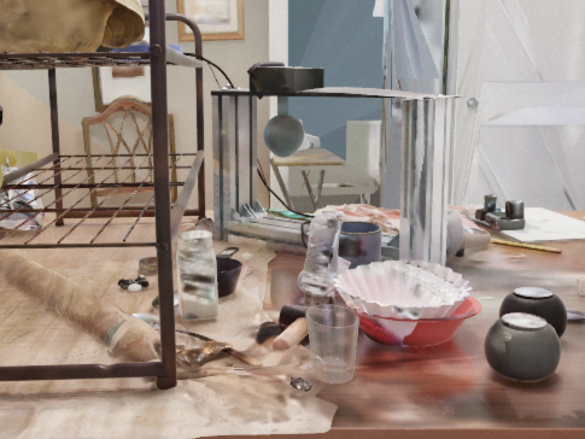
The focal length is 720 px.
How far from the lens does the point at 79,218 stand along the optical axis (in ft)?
4.898

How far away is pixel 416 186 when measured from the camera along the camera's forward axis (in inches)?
40.83

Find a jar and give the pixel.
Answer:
(193, 306)

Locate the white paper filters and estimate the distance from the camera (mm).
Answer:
(402, 281), 868 mm

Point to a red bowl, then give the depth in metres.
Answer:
(427,327), 0.755 metres

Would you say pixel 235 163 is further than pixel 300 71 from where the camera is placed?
Yes

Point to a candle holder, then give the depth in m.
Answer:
(540, 352), 0.675 m

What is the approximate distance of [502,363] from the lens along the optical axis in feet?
2.253

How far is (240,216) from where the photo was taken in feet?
4.209

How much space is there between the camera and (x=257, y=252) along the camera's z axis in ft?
3.923

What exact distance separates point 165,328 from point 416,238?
0.501 metres

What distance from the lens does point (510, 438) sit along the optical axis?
1.979 feet

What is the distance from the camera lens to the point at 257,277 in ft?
3.429

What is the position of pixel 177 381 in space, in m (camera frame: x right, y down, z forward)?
(-0.109, 0.155, 0.681)

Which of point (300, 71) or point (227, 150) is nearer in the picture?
point (300, 71)

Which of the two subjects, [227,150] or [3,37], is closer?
[3,37]

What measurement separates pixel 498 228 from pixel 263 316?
637 millimetres

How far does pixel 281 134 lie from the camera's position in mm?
1173

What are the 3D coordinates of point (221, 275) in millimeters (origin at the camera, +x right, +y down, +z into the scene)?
(-93, 73, 930)

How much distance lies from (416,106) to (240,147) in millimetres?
353

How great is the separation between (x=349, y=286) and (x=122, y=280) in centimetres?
34.8
